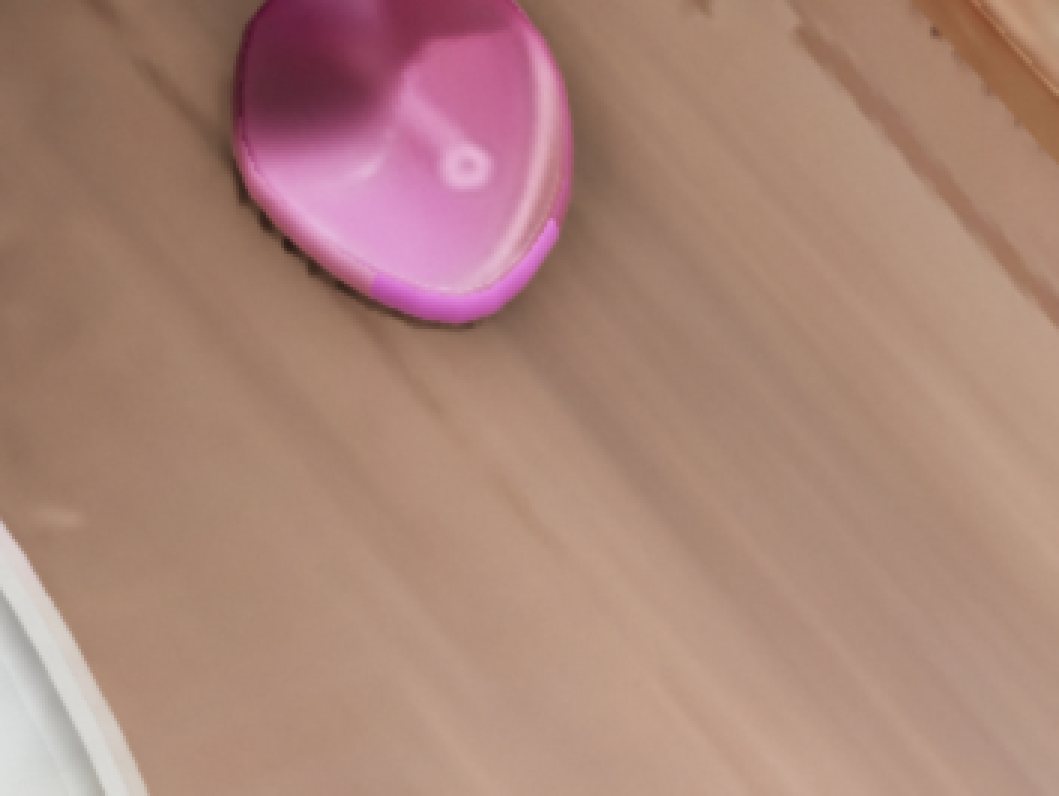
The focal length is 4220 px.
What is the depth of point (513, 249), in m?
0.48
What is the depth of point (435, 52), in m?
0.48
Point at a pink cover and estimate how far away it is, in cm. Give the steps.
Location: (354, 97)
Endpoints: (263, 3), (553, 245)
Apparent size = sqrt((553 - 263)^2 + (245 - 3)^2) = 378 px
Physical size: about 4.3 cm
Distance from the camera = focal length * physical size / apparent size = 4220 * 4.3 / 378 = 48.0 cm
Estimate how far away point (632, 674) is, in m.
0.48
